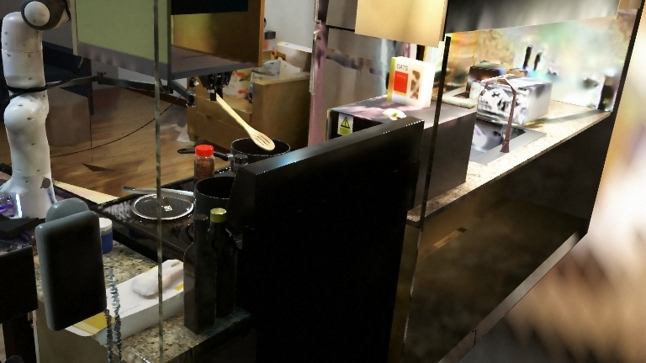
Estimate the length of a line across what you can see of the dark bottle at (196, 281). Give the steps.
True size ≈ 7.0 cm
Edge pixels: (183, 281), (216, 281)
Size in pixels = 216 − 183 = 33 px
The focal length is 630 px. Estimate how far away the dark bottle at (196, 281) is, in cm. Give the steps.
Distance = focal length × true size / size in pixels = 630 × 7.0 / 33 = 133.6 cm
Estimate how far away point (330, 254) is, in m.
1.794
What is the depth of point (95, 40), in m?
1.215
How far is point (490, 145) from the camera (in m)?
3.397
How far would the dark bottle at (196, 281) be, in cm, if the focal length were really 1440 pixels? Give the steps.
Distance = focal length × true size / size in pixels = 1440 × 7.0 / 33 = 305.5 cm
